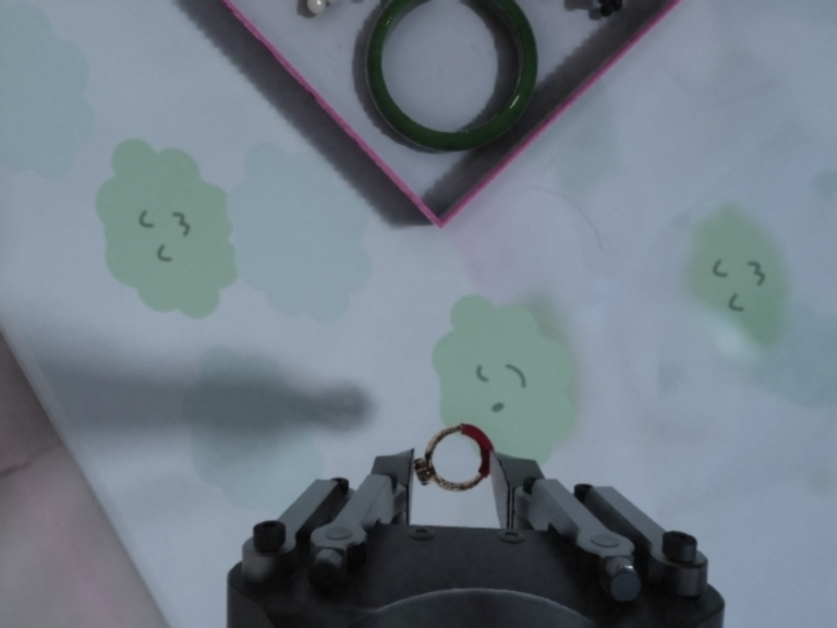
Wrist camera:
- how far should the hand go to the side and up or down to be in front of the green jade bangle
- The move is 0.5 centimetres left and 12.6 centimetres up.
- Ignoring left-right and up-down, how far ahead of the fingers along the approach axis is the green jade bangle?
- About 5.1 centimetres, forward only.
